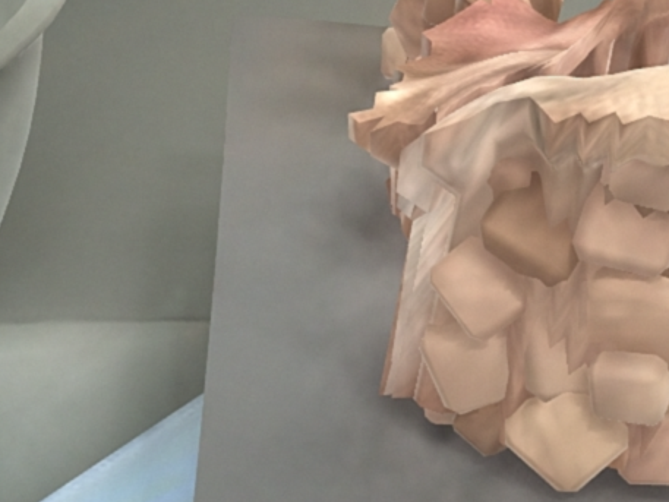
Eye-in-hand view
Query: What's the depth of point (x=341, y=305) in this frame, in mm?
Result: approx. 206 millimeters
Query: What distance is there between point (x=413, y=207) and point (x=501, y=6), in mm?
Result: approx. 82 millimeters
Query: Which is the more distant of point (x=454, y=47) and point (x=413, y=207)?
Result: point (x=454, y=47)
Query: i need the depth for point (x=62, y=441)
Report lengths in mm.
Result: approx. 271 millimeters
Query: Is the gap between the camera and point (x=501, y=6) smaller than 400 millimeters? Write 1 for yes and 0 for no.
Result: 1
